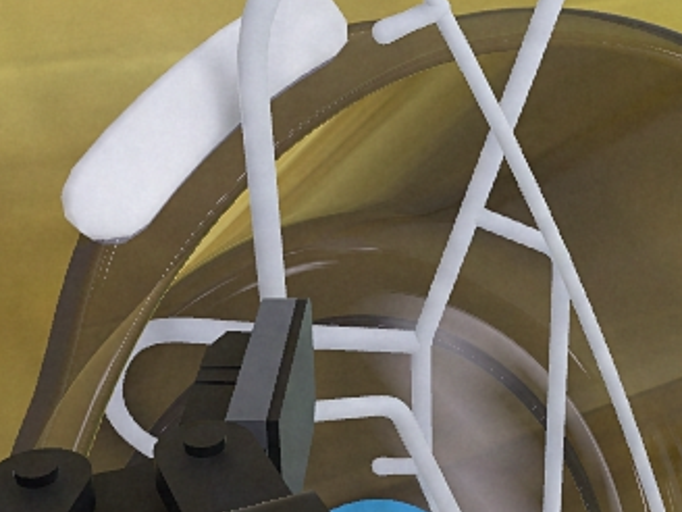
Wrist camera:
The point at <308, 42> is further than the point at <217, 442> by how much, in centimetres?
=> About 18.4 centimeters
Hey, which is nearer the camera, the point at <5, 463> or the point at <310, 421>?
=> The point at <5, 463>
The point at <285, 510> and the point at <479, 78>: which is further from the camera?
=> The point at <479, 78>
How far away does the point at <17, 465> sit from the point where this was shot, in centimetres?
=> About 16.1 centimeters
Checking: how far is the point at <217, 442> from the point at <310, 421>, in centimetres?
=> About 4.5 centimeters
